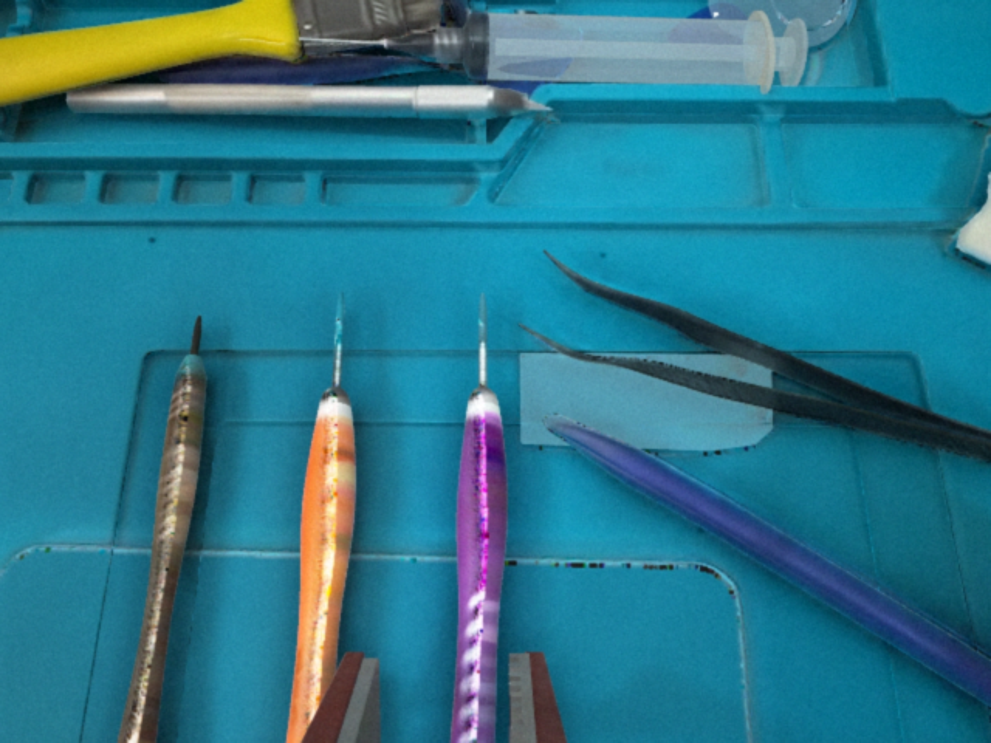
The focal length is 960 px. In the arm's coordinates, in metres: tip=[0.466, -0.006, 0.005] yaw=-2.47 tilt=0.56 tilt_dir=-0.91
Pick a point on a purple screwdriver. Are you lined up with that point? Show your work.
Purple screwdriver: at (482, 598)
Going straight down, the gripper lands at: (447, 706)
Gap right in the picture ≈ 0.008 m
Gap up in the picture ≈ 0.021 m
Picture right, in the arm's axes = (cos(yaw), sin(yaw)) = (cos(-2.47), sin(-2.47)) = (-0.783, -0.622)
Picture up, in the arm's axes = (-sin(yaw), cos(yaw)) = (0.622, -0.783)
Move = gap right · picture right + gap up · picture up = 0.008 · (-0.783, -0.622) + 0.021 · (0.622, -0.783) = (0.007, -0.021) m
New position = tip + move = (0.466, -0.006) + (0.007, -0.021) = (0.473, -0.027) m
Length of the move = √(0.007² + (-0.021)²) = 0.022 m
Lined up (within 0.02 m)? 0.022 ≥ 0.02, so no
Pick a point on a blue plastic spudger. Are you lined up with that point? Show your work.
Blue plastic spudger: at (638, 466)
Going straight down, the gripper lands at: (447, 706)
Gap right in the picture ≈ 0.044 m
Gap up in the picture ≈ 0.052 m
Picture right, in the arm's axes = (cos(yaw), sin(yaw)) = (cos(-2.47), sin(-2.47)) = (-0.783, -0.622)
Picture up, in the arm's axes = (-sin(yaw), cos(yaw)) = (0.622, -0.783)
Move = gap right · picture right + gap up · picture up = 0.044 · (-0.783, -0.622) + 0.052 · (0.622, -0.783) = (-0.002, -0.068) m
New position = tip + move = (0.466, -0.006) + (-0.002, -0.068) = (0.464, -0.074) m
Length of the move = √((-0.002)² + (-0.068)²) = 0.068 m
Lined up (within 0.02 m)? 0.068 ≥ 0.02, so no
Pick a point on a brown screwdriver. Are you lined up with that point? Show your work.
Brown screwdriver: at (178, 466)
Going straight down, the gripper lands at: (447, 706)
Gap right in the picture ≈ -0.061 m
Gap up in the picture ≈ 0.051 m
Picture right, in the arm's axes = (cos(yaw), sin(yaw)) = (cos(-2.47), sin(-2.47)) = (-0.783, -0.622)
Picture up, in the arm's axes = (-sin(yaw), cos(yaw)) = (0.622, -0.783)
Move = gap right · picture right + gap up · picture up = -0.061 · (-0.783, -0.622) + 0.051 · (0.622, -0.783) = (0.079, -0.002) m
New position = tip + move = (0.466, -0.006) + (0.079, -0.002) = (0.545, -0.008) m
Length of the move = √(0.079² + (-0.002)²) = 0.079 m
Lined up (within 0.02 m)? 0.079 ≥ 0.02, so no
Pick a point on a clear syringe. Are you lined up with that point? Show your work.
Clear syringe: at (661, 48)
Going straight down, the gripper lands at: (447, 706)
Gap right in the picture ≈ 0.056 m
Gap up in the picture ≈ 0.167 m
Picture right, in the arm's axes = (cos(yaw), sin(yaw)) = (cos(-2.47), sin(-2.47)) = (-0.783, -0.622)
Picture up, in the arm's axes = (-sin(yaw), cos(yaw)) = (0.622, -0.783)
Move = gap right · picture right + gap up · picture up = 0.056 · (-0.783, -0.622) + 0.167 · (0.622, -0.783) = (0.060, -0.166) m
New position = tip + move = (0.466, -0.006) + (0.060, -0.166) = (0.526, -0.172) m
Length of the move = √(0.060² + (-0.166)²) = 0.177 m
Lined up (within 0.02 m)? 0.177 ≥ 0.02, so no
